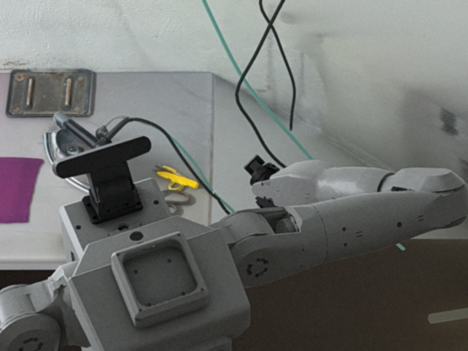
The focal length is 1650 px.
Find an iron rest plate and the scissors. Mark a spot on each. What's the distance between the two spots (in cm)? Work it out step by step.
Iron rest plate: at (72, 94), depth ≈ 426.5 cm
Scissors: at (175, 206), depth ≈ 402.4 cm
Gap across the image ≈ 39.7 cm
Depth gap = 426.5 − 402.4 = 24.1 cm
Distance = √(gap across the image² + depth gap²) = √(39.7² + 24.1²) = 46.4 cm
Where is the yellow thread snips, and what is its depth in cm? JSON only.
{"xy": [171, 176], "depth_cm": 408.2}
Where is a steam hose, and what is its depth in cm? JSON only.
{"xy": [225, 203], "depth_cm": 410.5}
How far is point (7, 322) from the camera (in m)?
2.88
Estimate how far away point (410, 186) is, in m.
3.20
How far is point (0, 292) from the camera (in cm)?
292.8
